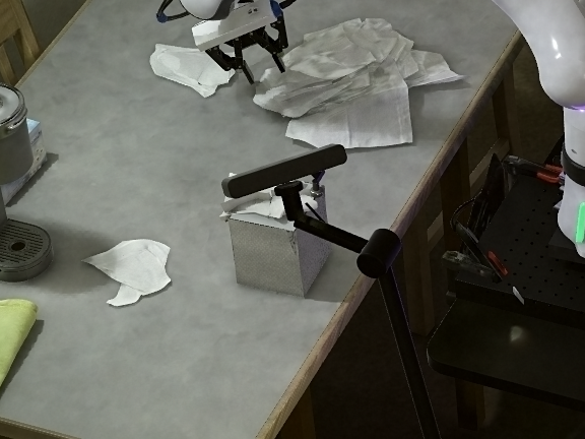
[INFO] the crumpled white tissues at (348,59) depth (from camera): 4.4 m
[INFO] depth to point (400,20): 4.5 m
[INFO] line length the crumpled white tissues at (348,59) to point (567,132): 0.6 m
